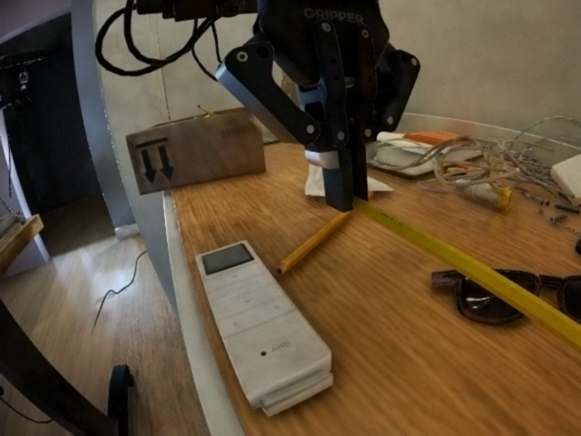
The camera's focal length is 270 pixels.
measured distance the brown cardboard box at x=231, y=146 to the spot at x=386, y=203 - 0.26 m
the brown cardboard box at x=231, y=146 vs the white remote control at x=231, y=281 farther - the brown cardboard box
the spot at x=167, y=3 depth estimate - 0.14 m
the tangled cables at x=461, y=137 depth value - 0.22 m
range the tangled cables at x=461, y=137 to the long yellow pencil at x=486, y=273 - 0.20 m
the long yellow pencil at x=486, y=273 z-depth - 0.08 m
